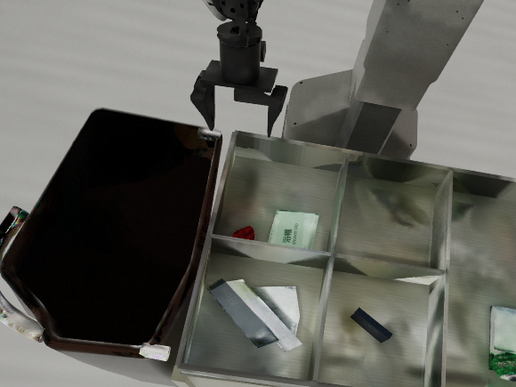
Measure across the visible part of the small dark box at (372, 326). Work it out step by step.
Physical size ≈ 7.5 cm
Endpoints: (354, 312), (388, 339)
Size in pixels = sqrt((388 - 354)^2 + (339 - 312)^2) = 43 px
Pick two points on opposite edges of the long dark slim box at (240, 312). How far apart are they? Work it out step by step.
Physical size ≈ 14.6 cm
Endpoints: (213, 283), (268, 344)
Size in pixels = sqrt((268 - 213)^2 + (344 - 283)^2) = 82 px
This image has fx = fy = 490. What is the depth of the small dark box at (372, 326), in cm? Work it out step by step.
Distance from the camera = focal length * physical size / size in pixels = 490 * 7.5 / 43 = 85.5 cm
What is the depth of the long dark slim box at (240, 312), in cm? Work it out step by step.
Distance from the camera = focal length * physical size / size in pixels = 490 * 14.6 / 82 = 87.2 cm
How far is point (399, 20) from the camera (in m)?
1.015
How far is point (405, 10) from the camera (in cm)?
99.1
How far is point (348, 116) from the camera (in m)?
1.496
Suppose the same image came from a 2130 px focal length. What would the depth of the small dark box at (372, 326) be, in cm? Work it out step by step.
Distance from the camera = focal length * physical size / size in pixels = 2130 * 7.5 / 43 = 371.5 cm
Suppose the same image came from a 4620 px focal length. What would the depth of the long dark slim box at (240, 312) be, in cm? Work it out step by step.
Distance from the camera = focal length * physical size / size in pixels = 4620 * 14.6 / 82 = 822.6 cm
